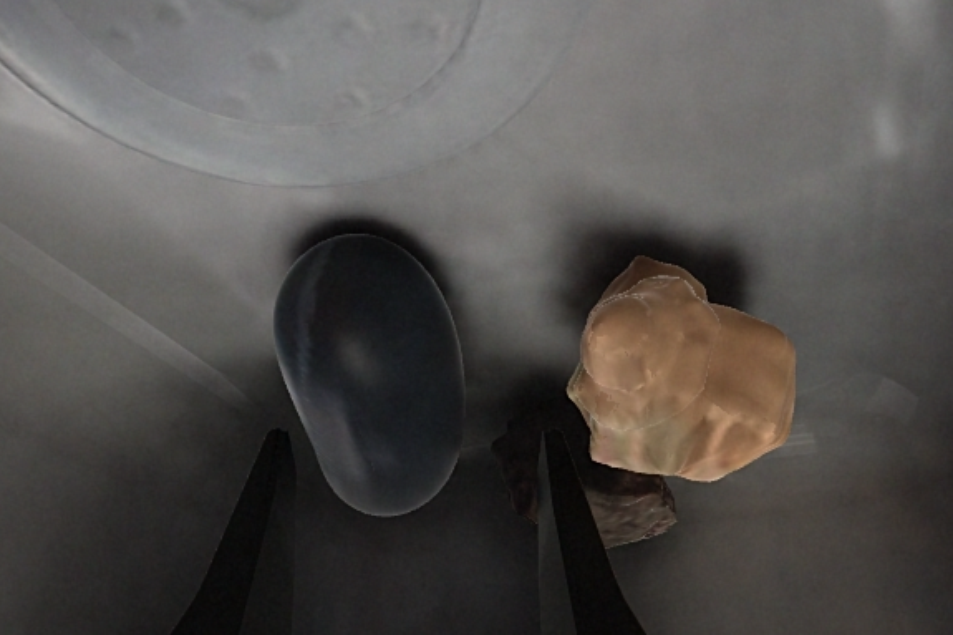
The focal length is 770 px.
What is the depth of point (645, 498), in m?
0.135
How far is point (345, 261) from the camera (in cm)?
9.5
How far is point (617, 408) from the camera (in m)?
0.092
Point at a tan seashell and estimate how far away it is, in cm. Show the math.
Position in the image: (716, 412)
Edges: (659, 474), (709, 303)
Apparent size = √((709 - 659)² + (474 - 303)²) = 178 px
Real size ≈ 2.2 cm
Depth = focal length · real size / apparent size = 770 · 2.2 / 178 = 9.5 cm
